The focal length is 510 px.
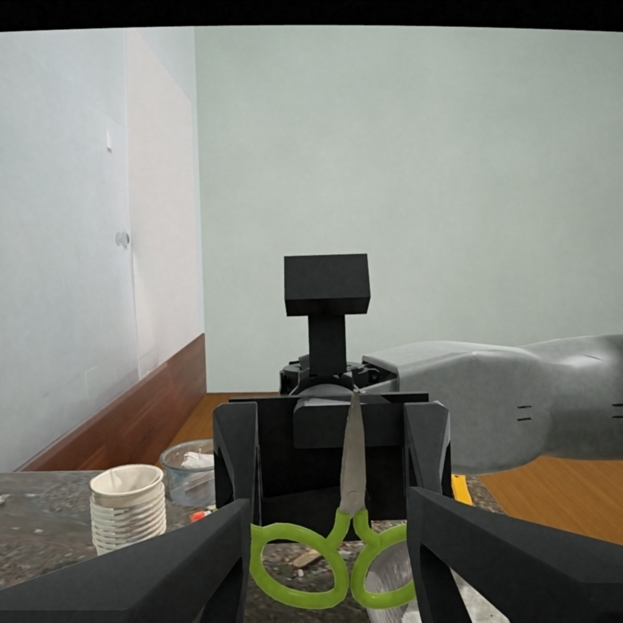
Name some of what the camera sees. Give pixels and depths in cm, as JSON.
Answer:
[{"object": "nested cups", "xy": [104, 521], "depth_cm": 41.2}, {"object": "paper cup", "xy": [133, 479], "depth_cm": 46.5}, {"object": "green scissors", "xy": [349, 480], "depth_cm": 16.1}]

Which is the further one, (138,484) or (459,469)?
(138,484)

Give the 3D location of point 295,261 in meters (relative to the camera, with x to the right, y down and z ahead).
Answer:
(-0.008, -0.025, 0.257)

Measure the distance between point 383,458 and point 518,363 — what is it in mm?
160

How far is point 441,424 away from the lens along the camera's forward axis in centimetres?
22.0

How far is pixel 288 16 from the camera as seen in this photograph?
0.019 meters

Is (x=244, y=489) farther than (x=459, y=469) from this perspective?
No

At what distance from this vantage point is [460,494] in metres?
0.585

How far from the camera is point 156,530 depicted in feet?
1.418

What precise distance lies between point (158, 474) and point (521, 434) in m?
0.304

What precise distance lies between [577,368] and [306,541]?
0.303 meters

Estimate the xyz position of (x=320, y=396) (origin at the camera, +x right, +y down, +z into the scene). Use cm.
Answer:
(0.5, 4.4, 26.1)

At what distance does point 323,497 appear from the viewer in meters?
0.244

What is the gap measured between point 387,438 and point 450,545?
153 mm

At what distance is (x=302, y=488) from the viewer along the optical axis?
10.37 inches

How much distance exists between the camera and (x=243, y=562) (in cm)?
11.1

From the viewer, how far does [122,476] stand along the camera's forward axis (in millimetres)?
462
